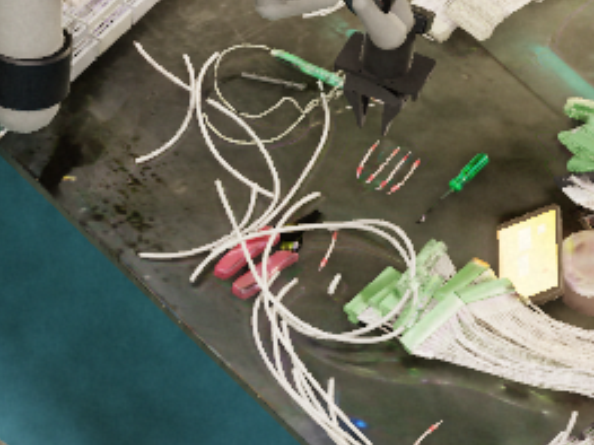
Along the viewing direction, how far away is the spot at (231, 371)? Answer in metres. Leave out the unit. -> 4.30
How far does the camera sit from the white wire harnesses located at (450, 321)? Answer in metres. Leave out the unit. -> 4.30
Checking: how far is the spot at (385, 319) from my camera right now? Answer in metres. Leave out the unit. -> 4.31
